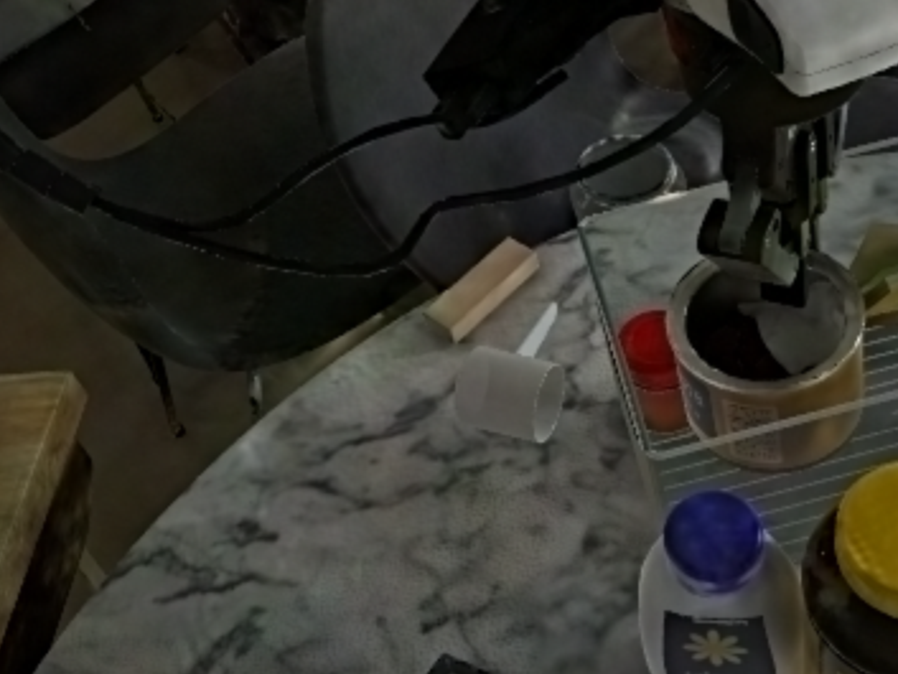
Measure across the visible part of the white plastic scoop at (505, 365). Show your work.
Real size ≈ 5.8 cm
Edges: (465, 359), (564, 375)
Apparent size = √((564 − 465)² + (375 − 359)²) = 100 px
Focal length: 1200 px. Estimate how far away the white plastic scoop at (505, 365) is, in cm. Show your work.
Distance from the camera = focal length × real size ÷ apparent size = 1200 × 5.8 ÷ 100 = 69.6 cm
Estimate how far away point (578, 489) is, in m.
0.647
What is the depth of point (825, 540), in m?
0.457
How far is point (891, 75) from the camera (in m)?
1.274
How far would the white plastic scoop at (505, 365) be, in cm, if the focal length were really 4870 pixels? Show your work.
Distance from the camera = focal length × real size ÷ apparent size = 4870 × 5.8 ÷ 100 = 282.5 cm
